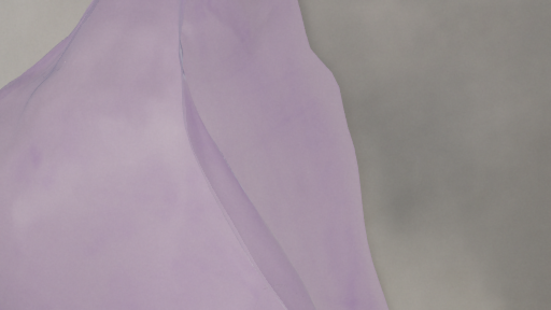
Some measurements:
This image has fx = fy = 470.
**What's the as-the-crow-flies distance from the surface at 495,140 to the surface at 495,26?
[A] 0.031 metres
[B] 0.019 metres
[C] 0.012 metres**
A

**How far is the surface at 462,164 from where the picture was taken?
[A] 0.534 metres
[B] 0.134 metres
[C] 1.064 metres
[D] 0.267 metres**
B

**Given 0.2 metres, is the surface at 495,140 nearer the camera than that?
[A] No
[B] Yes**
B

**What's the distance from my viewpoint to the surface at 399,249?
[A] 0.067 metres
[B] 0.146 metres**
B

